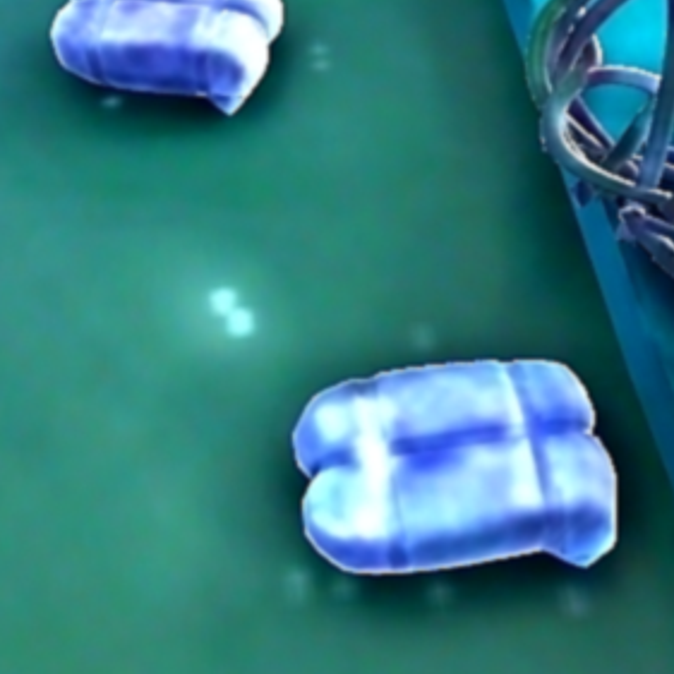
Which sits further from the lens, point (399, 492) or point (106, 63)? point (106, 63)
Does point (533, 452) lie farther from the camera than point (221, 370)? no
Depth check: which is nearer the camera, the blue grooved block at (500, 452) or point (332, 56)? blue grooved block at (500, 452)
